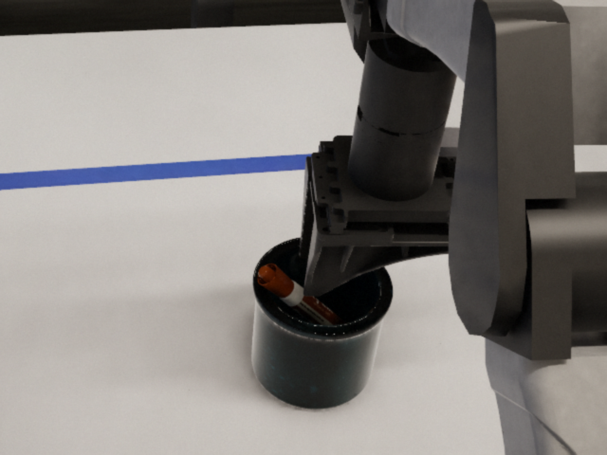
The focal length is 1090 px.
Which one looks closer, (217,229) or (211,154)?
(217,229)

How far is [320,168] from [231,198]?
0.294 meters

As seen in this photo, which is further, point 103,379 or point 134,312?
point 134,312

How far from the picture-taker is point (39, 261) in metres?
0.929

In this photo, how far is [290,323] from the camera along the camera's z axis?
77.5cm

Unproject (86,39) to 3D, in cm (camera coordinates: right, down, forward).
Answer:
(-23.6, -20.5, 118.9)

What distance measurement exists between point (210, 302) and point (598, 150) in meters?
0.459

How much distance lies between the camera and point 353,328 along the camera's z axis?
77.8cm

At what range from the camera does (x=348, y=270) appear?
2.481 feet

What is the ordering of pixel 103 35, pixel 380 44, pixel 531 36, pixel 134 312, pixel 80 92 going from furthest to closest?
1. pixel 103 35
2. pixel 80 92
3. pixel 134 312
4. pixel 380 44
5. pixel 531 36

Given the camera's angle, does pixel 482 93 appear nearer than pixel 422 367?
Yes

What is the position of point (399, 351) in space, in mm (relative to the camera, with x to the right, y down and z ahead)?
(78, 101, 890)

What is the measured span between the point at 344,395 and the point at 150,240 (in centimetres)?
24.1

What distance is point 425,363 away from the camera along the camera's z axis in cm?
88.3

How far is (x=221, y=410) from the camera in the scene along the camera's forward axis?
82.8 cm

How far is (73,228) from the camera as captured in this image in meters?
0.963

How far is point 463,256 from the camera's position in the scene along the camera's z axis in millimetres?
426

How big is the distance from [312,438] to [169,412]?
4.30 inches

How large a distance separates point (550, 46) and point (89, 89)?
79.7cm

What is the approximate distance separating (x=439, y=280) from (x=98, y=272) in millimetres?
295

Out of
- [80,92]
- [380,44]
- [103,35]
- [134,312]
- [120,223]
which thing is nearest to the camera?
[380,44]

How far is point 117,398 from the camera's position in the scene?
2.714ft

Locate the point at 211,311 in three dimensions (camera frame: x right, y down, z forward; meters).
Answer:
(-0.076, 0.069, 0.904)
